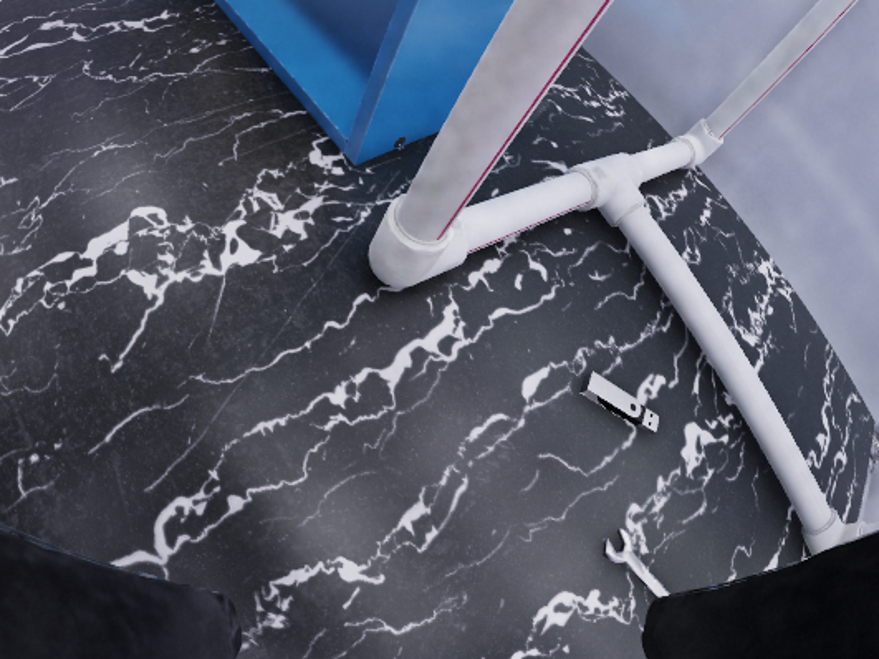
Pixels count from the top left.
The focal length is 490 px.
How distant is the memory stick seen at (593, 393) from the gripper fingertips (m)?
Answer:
0.219 m
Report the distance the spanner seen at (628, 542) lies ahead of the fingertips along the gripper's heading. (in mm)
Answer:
158 mm
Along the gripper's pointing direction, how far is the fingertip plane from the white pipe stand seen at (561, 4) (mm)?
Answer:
59 mm
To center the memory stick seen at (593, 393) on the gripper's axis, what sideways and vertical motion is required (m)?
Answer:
Right 0.086 m and down 0.024 m
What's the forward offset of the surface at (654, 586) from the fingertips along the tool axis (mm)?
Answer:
148 mm
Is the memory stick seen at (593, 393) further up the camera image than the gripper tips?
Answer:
Yes
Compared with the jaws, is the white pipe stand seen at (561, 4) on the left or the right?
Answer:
Right
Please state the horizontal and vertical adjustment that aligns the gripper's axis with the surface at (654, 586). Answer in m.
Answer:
Right 0.118 m and down 0.130 m
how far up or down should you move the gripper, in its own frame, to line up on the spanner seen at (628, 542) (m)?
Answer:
Down 0.102 m
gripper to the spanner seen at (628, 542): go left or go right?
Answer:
Right
